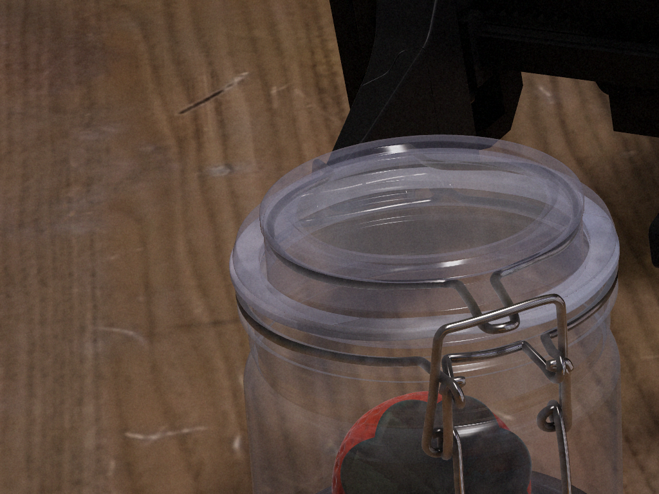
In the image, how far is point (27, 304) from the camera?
727mm

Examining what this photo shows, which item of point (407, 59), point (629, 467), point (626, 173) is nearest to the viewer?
point (629, 467)

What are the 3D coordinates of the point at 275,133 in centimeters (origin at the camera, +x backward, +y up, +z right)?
(-82.4, 3.5, -1.7)

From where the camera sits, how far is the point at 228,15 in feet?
3.029

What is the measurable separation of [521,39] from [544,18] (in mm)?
12

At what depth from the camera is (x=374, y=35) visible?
2.283ft

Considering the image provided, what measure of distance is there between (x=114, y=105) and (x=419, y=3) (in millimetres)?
202

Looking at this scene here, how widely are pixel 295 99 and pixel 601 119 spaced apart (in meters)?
0.100

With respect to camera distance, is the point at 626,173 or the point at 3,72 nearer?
the point at 626,173

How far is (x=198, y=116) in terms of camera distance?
841 mm

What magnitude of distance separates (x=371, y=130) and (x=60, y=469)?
111 mm

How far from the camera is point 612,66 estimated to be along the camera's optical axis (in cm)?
67.3

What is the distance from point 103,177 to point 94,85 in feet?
0.253

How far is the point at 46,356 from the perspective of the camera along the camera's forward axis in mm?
697

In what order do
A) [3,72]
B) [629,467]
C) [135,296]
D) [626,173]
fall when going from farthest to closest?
1. [3,72]
2. [626,173]
3. [135,296]
4. [629,467]

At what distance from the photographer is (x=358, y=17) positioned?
69.6 cm

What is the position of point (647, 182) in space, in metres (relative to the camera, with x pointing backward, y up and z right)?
(-0.770, 0.018, 0.092)

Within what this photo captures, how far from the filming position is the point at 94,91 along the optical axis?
86.8 centimetres

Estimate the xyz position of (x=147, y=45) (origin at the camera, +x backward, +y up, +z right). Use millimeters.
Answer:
(-902, 68, -61)

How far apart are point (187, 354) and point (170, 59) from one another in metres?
0.217

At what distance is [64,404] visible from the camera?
2.207 feet

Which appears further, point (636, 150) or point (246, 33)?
point (246, 33)

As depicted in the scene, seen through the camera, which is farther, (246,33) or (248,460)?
(246,33)
